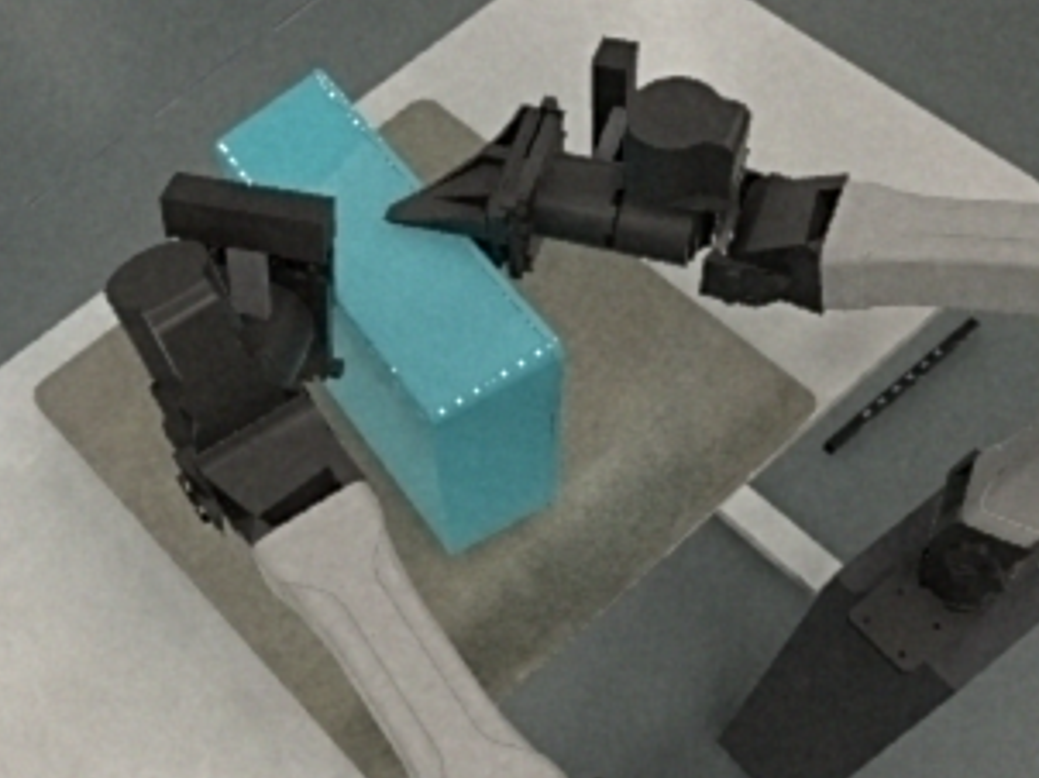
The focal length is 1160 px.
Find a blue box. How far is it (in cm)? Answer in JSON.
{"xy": [459, 456], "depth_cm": 80.1}
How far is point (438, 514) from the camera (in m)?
0.892
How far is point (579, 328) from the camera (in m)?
1.031
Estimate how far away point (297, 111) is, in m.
0.861
